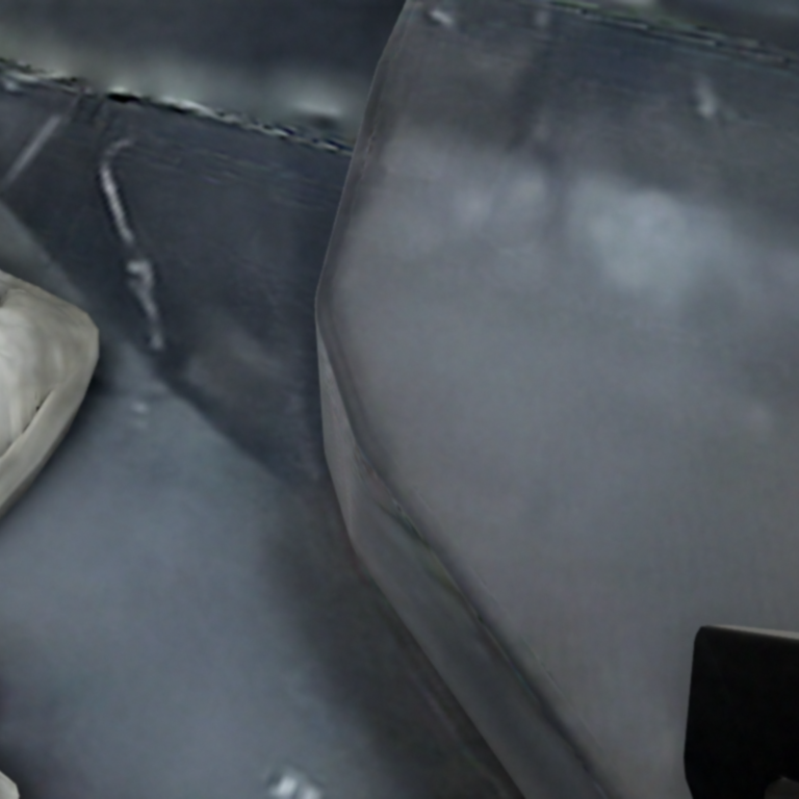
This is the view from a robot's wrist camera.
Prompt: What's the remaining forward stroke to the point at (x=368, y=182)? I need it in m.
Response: Approximately 0.073 meters

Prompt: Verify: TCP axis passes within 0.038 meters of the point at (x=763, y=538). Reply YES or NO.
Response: NO

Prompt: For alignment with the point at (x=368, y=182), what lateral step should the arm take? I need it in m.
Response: Right by 0.011 meters

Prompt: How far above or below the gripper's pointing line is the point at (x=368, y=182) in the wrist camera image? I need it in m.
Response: Up by 0.043 meters

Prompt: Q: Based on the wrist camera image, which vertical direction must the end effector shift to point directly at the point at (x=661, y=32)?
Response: Up

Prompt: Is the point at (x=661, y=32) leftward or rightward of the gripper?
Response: Right

